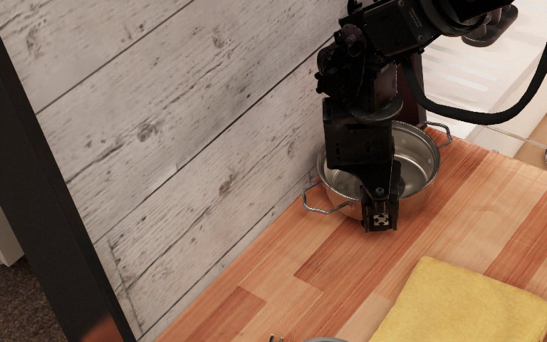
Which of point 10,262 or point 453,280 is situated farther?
point 10,262

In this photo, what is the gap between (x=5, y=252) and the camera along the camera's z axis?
133.7 cm

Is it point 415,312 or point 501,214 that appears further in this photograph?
point 501,214

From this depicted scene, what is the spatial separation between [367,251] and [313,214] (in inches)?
2.37

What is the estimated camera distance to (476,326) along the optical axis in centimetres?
57.0

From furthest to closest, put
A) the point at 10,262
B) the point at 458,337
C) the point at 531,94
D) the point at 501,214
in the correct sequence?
the point at 10,262 > the point at 501,214 > the point at 458,337 > the point at 531,94

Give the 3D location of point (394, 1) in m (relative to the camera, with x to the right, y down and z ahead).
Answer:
(0.065, -0.092, 0.452)

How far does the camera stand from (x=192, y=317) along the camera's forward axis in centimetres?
62.1

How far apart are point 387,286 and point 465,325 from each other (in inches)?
2.72

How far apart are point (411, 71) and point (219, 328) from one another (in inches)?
9.55

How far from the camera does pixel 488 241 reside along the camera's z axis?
0.637 metres

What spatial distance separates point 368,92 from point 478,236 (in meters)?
0.168

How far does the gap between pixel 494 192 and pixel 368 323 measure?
16.2 cm

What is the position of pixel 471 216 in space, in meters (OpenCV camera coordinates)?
(0.156, 0.035, 0.658)

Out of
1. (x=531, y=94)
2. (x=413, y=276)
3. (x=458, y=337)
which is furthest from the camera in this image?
(x=413, y=276)

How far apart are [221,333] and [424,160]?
0.740ft

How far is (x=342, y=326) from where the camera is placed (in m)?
0.597

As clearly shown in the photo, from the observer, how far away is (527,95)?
433mm

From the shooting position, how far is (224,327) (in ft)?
2.002

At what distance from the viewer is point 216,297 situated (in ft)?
2.072

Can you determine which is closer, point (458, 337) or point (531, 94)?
point (531, 94)

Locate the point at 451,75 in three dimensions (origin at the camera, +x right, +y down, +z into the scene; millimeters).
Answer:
(167, -90, 789)

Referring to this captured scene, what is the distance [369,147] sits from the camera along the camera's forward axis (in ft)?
1.918
